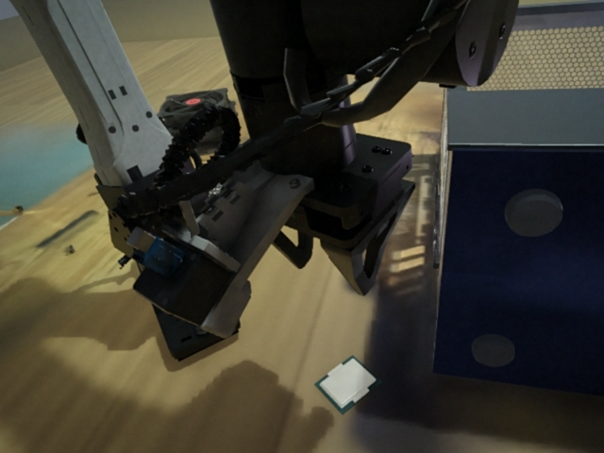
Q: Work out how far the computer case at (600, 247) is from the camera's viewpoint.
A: 254 mm.
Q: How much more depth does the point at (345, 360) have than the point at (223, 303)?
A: 183 mm.
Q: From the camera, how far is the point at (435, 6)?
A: 116 mm.
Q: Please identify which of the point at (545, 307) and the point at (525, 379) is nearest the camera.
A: The point at (545, 307).
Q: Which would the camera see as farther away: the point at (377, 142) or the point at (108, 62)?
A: The point at (108, 62).
